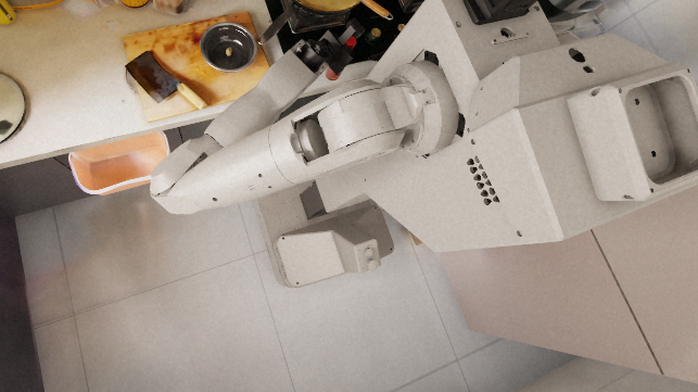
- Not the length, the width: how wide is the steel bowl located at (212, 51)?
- approx. 0.6 feet
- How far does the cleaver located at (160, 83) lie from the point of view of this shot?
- approx. 3.9 feet
